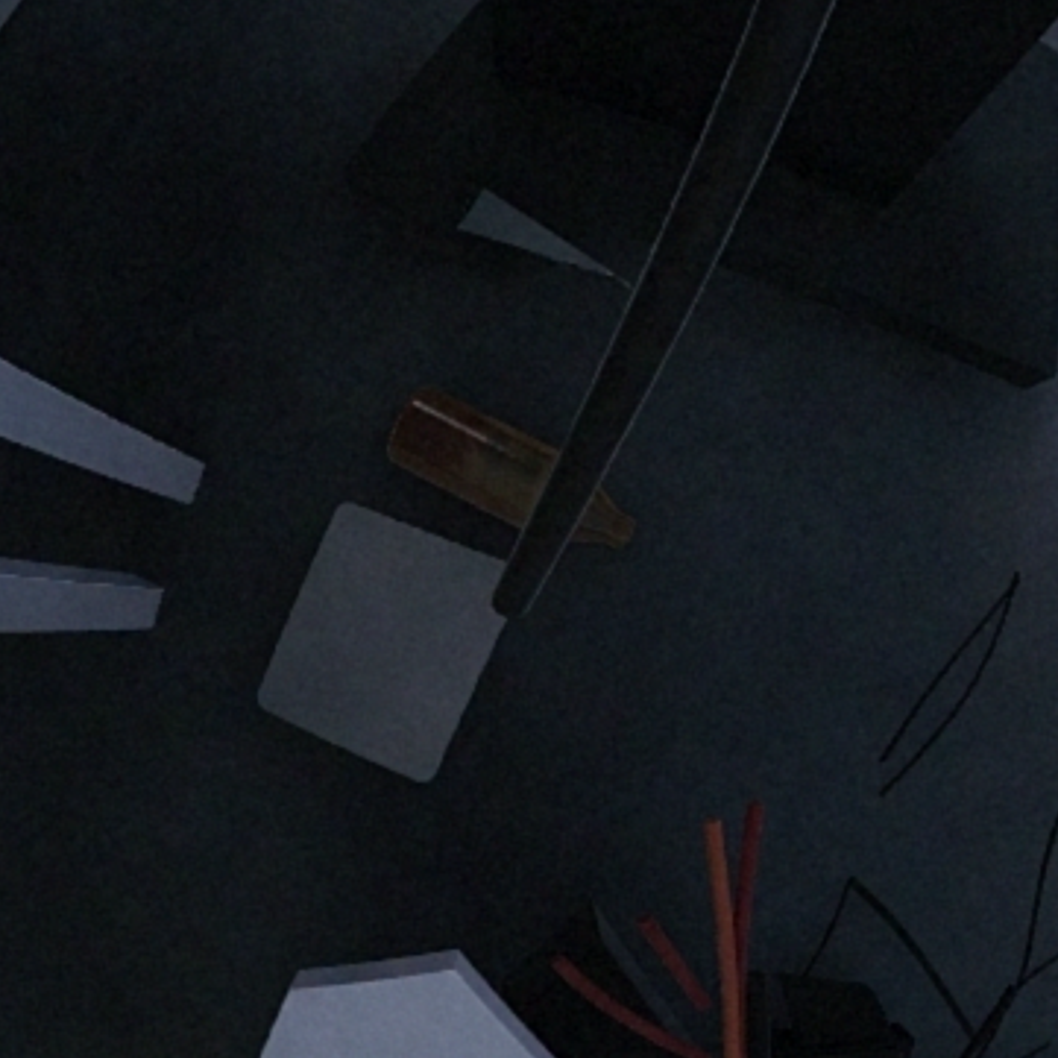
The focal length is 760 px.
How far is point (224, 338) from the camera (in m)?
0.645
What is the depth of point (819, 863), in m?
0.624
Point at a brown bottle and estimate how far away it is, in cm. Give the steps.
Position in the image: (417, 441)
Endpoints: (451, 491), (490, 416)
Size in pixels = sqrt((490 - 451)**2 + (491 - 416)**2) = 85 px
True size ~ 6.8 cm
Depth = focal length * true size / size in pixels = 760 * 6.8 / 85 = 60.8 cm
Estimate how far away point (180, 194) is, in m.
0.664
